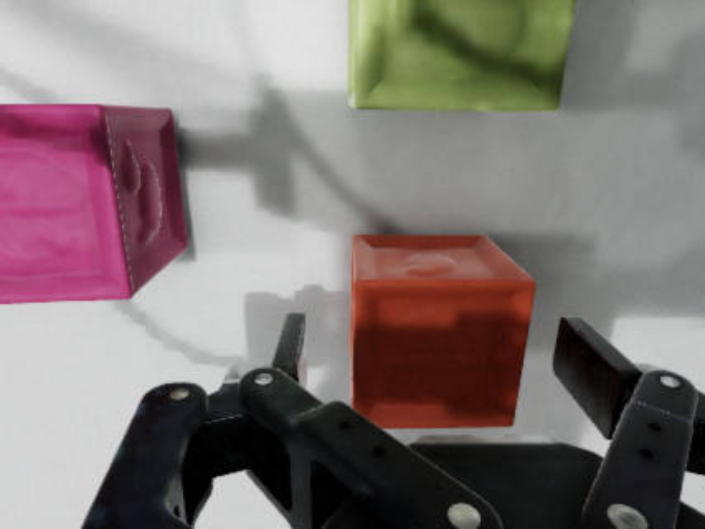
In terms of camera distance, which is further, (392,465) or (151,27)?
(151,27)

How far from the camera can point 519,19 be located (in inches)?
4.58

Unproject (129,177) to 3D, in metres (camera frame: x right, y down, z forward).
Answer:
(-0.066, -0.026, 0.139)

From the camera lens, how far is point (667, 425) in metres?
0.092

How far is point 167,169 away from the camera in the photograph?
170mm

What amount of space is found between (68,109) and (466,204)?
0.442 feet

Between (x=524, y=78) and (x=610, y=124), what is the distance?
7.4 centimetres

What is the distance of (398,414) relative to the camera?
154 mm

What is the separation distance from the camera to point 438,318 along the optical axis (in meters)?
0.144

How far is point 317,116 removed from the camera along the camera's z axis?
0.564ft

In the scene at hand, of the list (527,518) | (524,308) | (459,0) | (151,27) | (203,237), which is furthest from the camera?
(203,237)

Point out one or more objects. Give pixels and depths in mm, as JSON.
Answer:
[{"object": "orange cube", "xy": [446, 361], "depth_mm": 146}]

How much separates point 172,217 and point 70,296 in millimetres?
50

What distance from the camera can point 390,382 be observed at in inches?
5.96

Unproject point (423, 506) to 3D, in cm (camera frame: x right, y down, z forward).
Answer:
(1.1, 3.7, 7.2)

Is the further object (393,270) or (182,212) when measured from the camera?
(182,212)

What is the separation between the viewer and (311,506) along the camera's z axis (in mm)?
94

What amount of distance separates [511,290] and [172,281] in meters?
0.132
